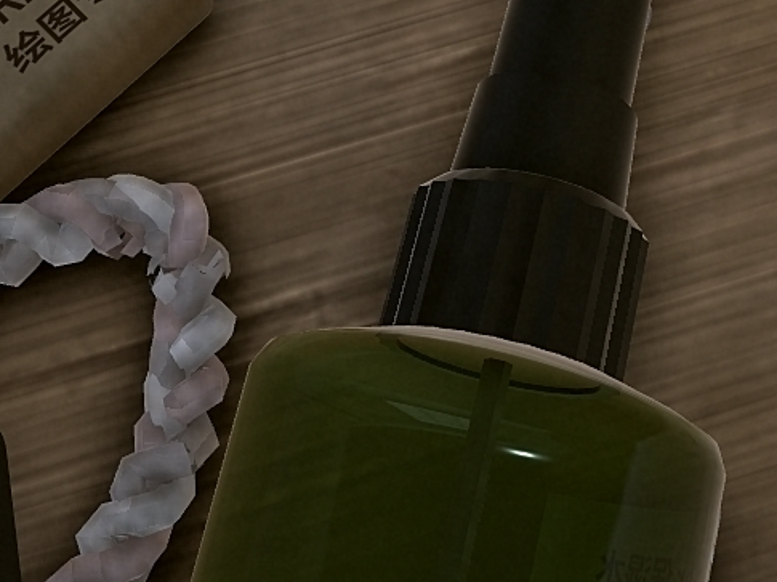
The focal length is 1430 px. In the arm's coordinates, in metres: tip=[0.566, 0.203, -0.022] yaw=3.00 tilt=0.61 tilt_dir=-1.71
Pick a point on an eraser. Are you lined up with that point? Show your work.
Eraser: pixel (28, 44)
Going straight down, the gripper lands at: (450, 521)
Offset right in the image: about -0.041 m
Offset up in the image: about 0.049 m
Image right, in the arm's axes = (cos(yaw), sin(yaw)) = (cos(3.00), sin(3.00)) = (-0.990, 0.141)
Image up, in the arm's axes = (-sin(yaw), cos(yaw)) = (-0.141, -0.990)
Move = offset right * image right + offset up * image up = -0.041 * (-0.990, 0.141) + 0.049 * (-0.141, -0.990) = (0.034, -0.054) m
Target = tip + move = (0.566, 0.203) + (0.034, -0.054) = (0.600, 0.149) m
Distance to move = sqrt(0.034^2 + (-0.054)^2) = 0.064 m
Lined up (within 0.02 m)? 0.064 >= 0.02, so no
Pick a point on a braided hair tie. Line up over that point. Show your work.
Braided hair tie: pixel (186, 282)
Going straight down, the gripper lands at: (450, 521)
Offset right in the image: about -0.026 m
Offset up in the image: about 0.026 m
Image right, in the arm's axes = (cos(yaw), sin(yaw)) = (cos(3.00), sin(3.00)) = (-0.990, 0.141)
Image up, in the arm's axes = (-sin(yaw), cos(yaw)) = (-0.141, -0.990)
Move = offset right * image right + offset up * image up = -0.026 * (-0.990, 0.141) + 0.026 * (-0.141, -0.990) = (0.022, -0.029) m
Target = tip + move = (0.566, 0.203) + (0.022, -0.029) = (0.588, 0.174) m
Distance to move = sqrt(0.022^2 + (-0.029)^2) = 0.036 m
Lined up before moving (within 0.02 m)? 0.036 >= 0.02, so no
